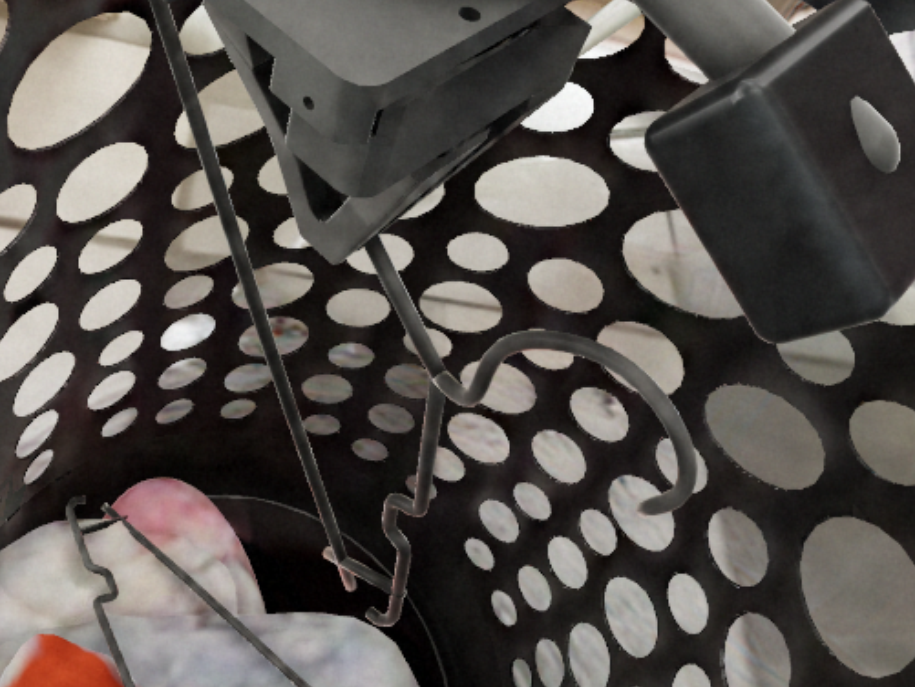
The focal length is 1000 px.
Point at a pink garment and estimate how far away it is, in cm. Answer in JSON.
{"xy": [172, 510], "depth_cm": 56.1}
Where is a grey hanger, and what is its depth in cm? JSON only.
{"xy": [287, 671], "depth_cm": 47.7}
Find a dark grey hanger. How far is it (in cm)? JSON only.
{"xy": [660, 505], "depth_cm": 21.6}
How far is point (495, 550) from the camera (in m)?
0.534
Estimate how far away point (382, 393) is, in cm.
54.0
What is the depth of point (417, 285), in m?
0.483
